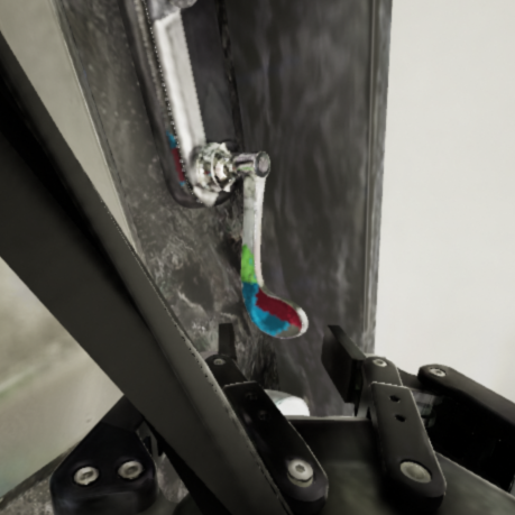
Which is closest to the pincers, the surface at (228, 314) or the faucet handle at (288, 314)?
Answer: Checking the surface at (228, 314) against the faucet handle, the one nearer my gripper is the faucet handle.
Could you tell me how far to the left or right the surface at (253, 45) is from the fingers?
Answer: For the fingers to line up with the surface at (253, 45), the hand should shift 7 millimetres to the left.
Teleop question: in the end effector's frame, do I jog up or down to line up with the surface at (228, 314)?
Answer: In the gripper's frame, the vertical direction toward the surface at (228, 314) is down.
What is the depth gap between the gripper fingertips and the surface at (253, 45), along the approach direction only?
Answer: The gripper's remaining advance to be level with the surface at (253, 45) is 110 millimetres.
